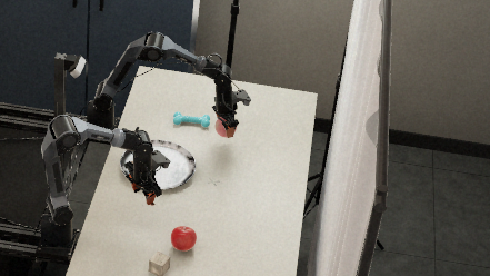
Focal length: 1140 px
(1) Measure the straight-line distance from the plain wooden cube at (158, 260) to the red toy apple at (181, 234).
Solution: 0.4 feet
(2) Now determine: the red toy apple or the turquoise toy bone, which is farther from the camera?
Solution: the turquoise toy bone
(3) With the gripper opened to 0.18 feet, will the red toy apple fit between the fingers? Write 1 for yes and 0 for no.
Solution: 0
